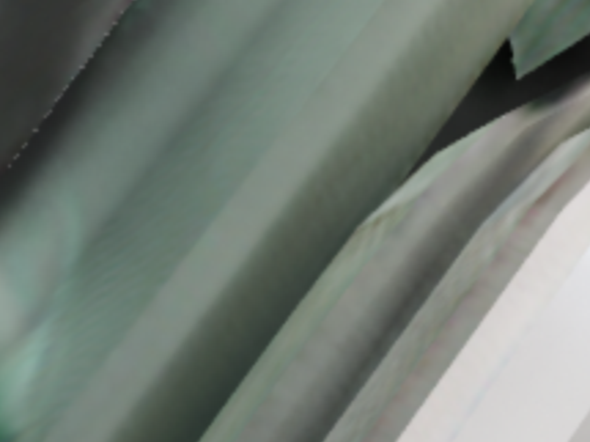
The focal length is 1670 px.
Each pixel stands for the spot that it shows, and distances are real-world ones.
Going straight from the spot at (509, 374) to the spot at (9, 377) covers 5.9cm.
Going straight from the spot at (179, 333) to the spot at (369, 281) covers 2.6cm.
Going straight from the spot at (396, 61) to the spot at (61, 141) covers 4.0cm.
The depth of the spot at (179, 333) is 18.2cm.
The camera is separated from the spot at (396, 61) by 19.4cm.
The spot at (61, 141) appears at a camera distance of 18.9cm.
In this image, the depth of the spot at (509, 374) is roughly 15.0cm.
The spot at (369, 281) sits 16.7cm from the camera.
